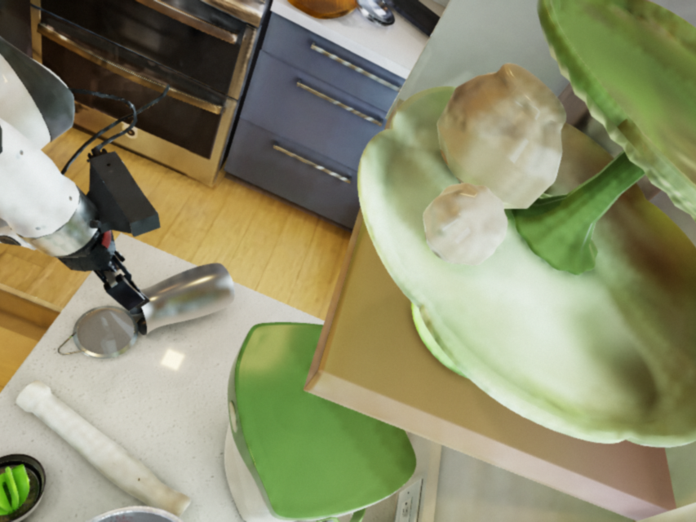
Operator: Determine whether the cocktail shaker at [205, 298] is positioned farther from the camera than the shiny silver kitchenware at [373, 11].
Robot: no
Operator: How far away from the viewer does the beige lumpy ball at [494, 138] sit in m?
Robot: roughly 0.34 m
Operator: The surface at [64, 288] — depth in m?
Robot: roughly 1.88 m
Operator: Distance of the surface at [316, 270] from the lens in m?
Robot: roughly 2.35 m
Operator: Of the drawer at [299, 112] and the surface at [638, 491], which one is farther from the camera?
Robot: the drawer at [299, 112]
Operator: Along the viewing direction, how far away is the surface at [135, 154] in m?
Robot: roughly 2.27 m
Operator: Depth ordering question: the surface at [673, 251] in front of the surface at [310, 184] relative to the camera?
Robot: yes
